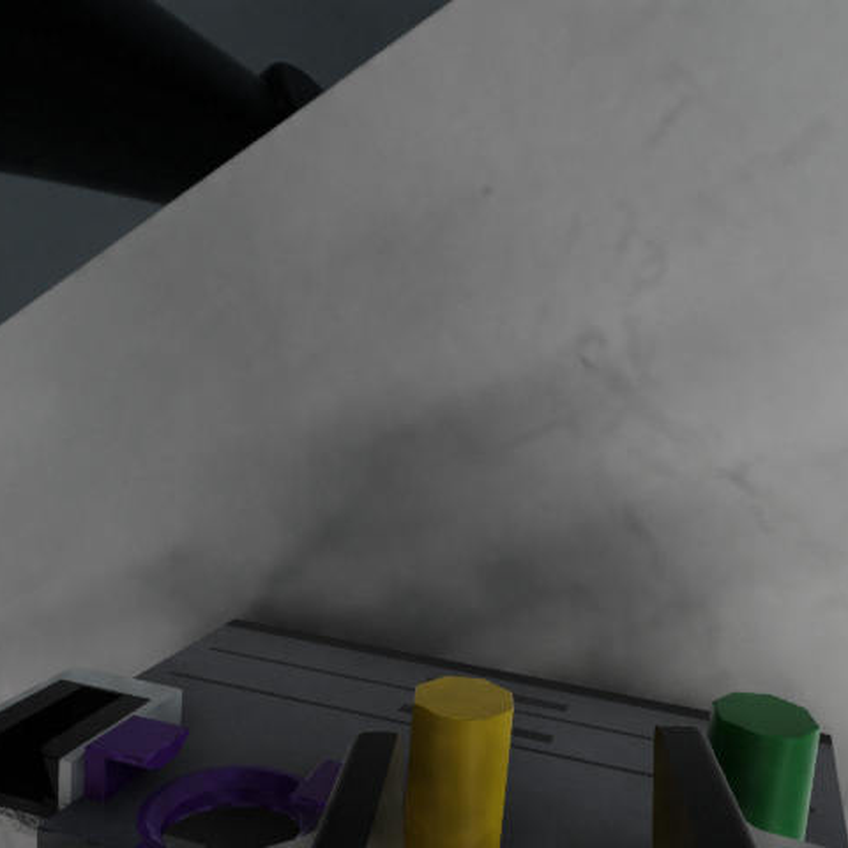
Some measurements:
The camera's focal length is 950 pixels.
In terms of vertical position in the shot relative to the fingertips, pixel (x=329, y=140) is further up.
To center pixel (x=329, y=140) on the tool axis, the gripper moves 4.9 cm to the left and 11.1 cm up.
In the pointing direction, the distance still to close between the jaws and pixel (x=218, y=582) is 13.8 cm.
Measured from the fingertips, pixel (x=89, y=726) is 9.8 cm away.
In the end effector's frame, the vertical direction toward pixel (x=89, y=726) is down.
